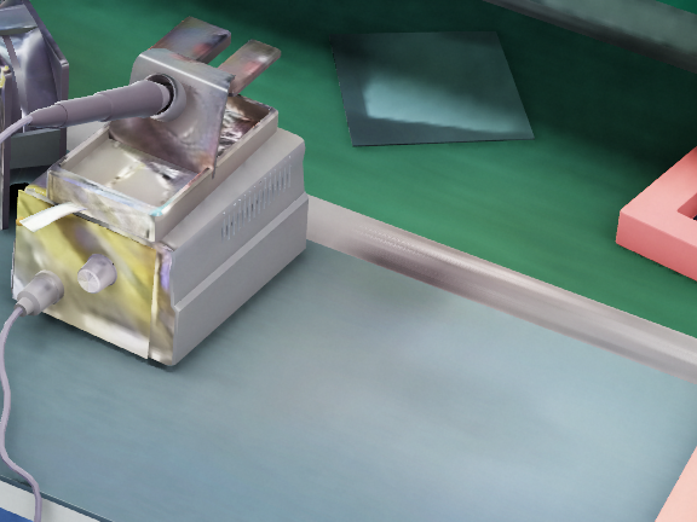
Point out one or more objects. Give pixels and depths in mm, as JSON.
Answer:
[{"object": "cord", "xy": [3, 378], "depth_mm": 2165}, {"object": "dark thin sheet", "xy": [447, 76], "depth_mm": 2492}, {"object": "soldering iron stand", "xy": [161, 156], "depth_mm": 2209}, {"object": "soldering station", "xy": [154, 279], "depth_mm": 2174}]

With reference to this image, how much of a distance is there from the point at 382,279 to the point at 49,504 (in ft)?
0.961

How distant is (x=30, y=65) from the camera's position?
2269mm

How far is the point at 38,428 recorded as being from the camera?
2.153m

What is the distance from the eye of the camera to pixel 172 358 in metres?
2.196

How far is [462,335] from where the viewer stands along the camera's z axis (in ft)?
7.394

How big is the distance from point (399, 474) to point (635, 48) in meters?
0.505

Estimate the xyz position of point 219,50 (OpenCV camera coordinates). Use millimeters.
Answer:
(-79, -129, 2245)

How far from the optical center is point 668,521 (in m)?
2.084

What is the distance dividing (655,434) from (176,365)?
29.0 cm

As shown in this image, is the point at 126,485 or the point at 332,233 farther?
the point at 332,233

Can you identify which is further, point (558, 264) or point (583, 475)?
point (558, 264)

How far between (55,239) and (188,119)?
4.26 inches

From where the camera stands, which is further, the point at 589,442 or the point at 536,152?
the point at 536,152

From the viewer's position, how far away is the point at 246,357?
7.287 ft

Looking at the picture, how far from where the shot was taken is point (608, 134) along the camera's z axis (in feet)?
8.051

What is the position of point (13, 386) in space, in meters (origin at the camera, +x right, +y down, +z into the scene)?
(-0.199, 0.074, 2.183)

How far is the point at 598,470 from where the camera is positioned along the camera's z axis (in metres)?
2.159
